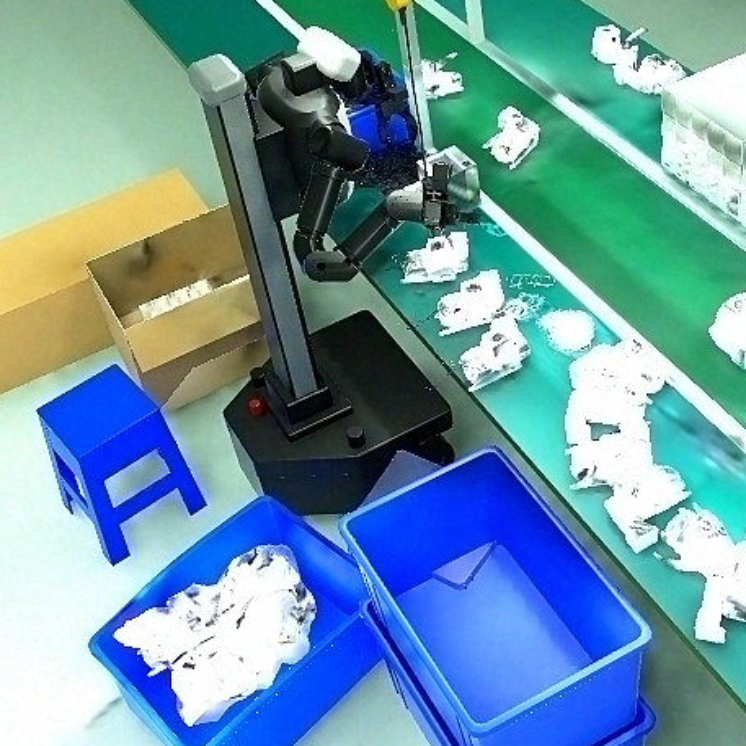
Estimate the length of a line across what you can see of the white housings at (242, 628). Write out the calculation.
True size ≈ 42.2 cm
Edges: (171, 671), (308, 590)
Apparent size = √((308 − 171)² + (671 − 590)²) = 159 px
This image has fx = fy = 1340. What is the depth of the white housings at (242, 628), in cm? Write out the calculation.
Depth = focal length × true size / apparent size = 1340 × 42.2 / 159 = 355.6 cm
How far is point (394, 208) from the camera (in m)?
3.349
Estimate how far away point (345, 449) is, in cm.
395.4
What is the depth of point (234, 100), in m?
3.366
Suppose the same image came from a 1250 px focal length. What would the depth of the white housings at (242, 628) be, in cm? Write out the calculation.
Depth = focal length × true size / apparent size = 1250 × 42.2 / 159 = 331.8 cm
